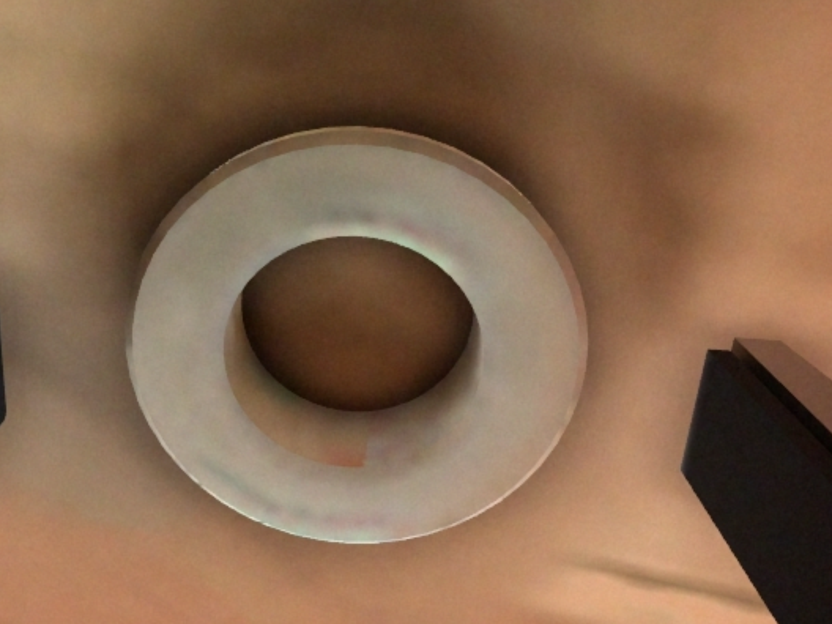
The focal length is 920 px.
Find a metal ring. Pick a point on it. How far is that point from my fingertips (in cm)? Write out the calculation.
Where the fingertips would meet: pixel (341, 382), depth: about 8.4 cm
Metal ring: pixel (421, 456), depth: about 8.6 cm
Ahead = object depth - fingertip depth = 8.6 - 8.4 = 0.2 cm
Right of the fingertips: about 0.7 cm
Down from the fingertips: about 0.7 cm
Straight-line distance = sqrt(ahead^2 + right^2 + down^2) = sqrt(0.2^2 + 0.7^2 + 0.7^2) = 1.0 cm
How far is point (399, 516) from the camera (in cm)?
8.8
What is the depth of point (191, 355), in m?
0.082
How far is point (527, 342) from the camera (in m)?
0.079
